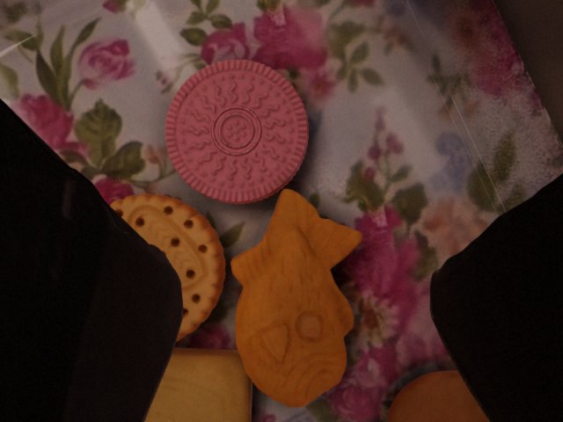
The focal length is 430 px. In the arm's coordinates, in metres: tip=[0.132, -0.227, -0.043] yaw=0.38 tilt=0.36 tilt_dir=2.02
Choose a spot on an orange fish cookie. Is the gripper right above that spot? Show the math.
Orange fish cookie: pixel (298, 298)
Where the gripper would land: (302, 246)
Gap right in the image ≈ -0.001 m
Gap up in the image ≈ -0.015 m
Image right, in the arm's axes = (cos(yaw), sin(yaw)) = (cos(0.38), sin(0.38)) = (0.929, 0.371)
Image up, in the arm's axes = (-sin(yaw), cos(yaw)) = (-0.371, 0.929)
Move = gap right · image right + gap up · image up = -0.001 · (0.929, 0.371) + (-0.015) · (-0.371, 0.929) = (0.005, -0.014) m
Goal = tip + move = (0.132, -0.227) + (0.005, -0.014) = (0.137, -0.241) m
Length of the move = √(0.005² + (-0.014)²) = 0.015 m
Lined up (within 0.02 m)? 0.015 < 0.02, so yes
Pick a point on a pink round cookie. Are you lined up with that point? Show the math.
Pink round cookie: pixel (231, 112)
Where the gripper would land: (302, 246)
Gap right in the image ≈ -0.022 m
Gap up in the image ≈ 0.042 m
Image right, in the arm's axes = (cos(yaw), sin(yaw)) = (cos(0.38), sin(0.38)) = (0.929, 0.371)
Image up, in the arm's axes = (-sin(yaw), cos(yaw)) = (-0.371, 0.929)
Move = gap right · image right + gap up · image up = -0.022 · (0.929, 0.371) + 0.042 · (-0.371, 0.929) = (-0.036, 0.031) m
Goal = tip + move = (0.132, -0.227) + (-0.036, 0.031) = (0.096, -0.196) m
Length of the move = √((-0.036)² + 0.031²) = 0.048 m
Lined up (within 0.02 m)? 0.048 ≥ 0.02, so no
